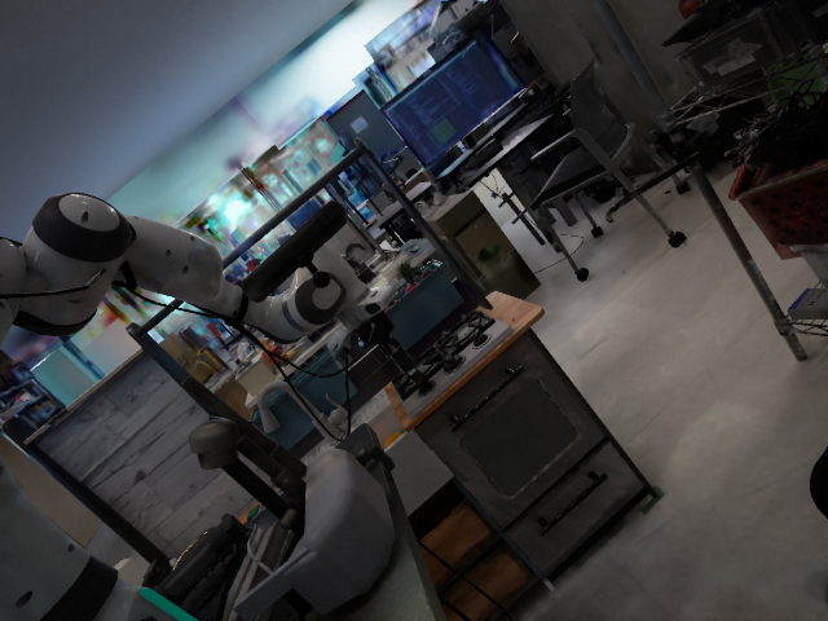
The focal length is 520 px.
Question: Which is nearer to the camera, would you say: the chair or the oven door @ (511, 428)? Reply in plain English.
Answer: Closer: the oven door

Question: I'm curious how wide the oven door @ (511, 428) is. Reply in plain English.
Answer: I'd say 0.325 m.

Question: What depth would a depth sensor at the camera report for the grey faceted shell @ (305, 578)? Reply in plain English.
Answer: It's 0.488 m away.

